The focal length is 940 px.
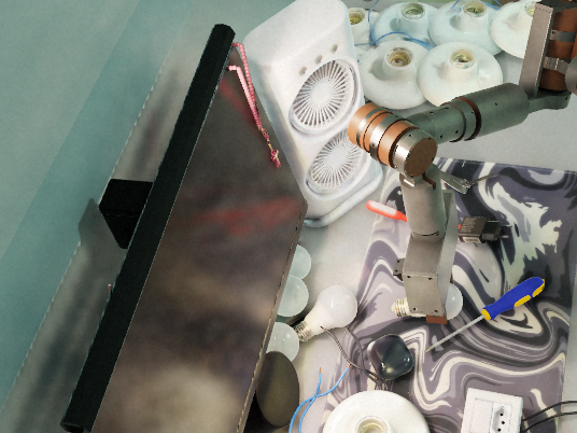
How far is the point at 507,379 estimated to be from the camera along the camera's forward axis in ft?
4.141

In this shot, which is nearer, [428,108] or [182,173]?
[182,173]

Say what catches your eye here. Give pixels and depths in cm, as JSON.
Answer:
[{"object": "black monitor", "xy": [208, 243], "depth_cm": 108.2}, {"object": "dark round disc", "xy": [280, 389], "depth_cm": 125.8}, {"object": "white light fixture", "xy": [395, 85], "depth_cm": 158.0}, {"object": "black usb charger", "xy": [475, 235], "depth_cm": 137.0}]

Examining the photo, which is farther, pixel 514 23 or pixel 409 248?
pixel 514 23

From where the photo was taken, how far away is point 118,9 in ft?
3.289

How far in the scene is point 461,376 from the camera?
1.276 meters

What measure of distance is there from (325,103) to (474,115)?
22.6 cm

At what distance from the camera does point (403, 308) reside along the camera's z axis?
1.313m

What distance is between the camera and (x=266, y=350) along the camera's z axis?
1242 mm

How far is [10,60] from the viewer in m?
0.827

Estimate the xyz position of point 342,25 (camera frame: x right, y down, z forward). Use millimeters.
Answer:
(71, -251, 1235)

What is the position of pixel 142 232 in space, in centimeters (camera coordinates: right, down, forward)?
(-14.3, 1.5, 91.6)

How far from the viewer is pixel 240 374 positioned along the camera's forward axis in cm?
117.3

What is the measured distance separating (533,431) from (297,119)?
20.07 inches

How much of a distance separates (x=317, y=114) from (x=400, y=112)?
305mm

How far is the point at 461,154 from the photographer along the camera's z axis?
1502mm

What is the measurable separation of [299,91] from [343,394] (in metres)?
0.419
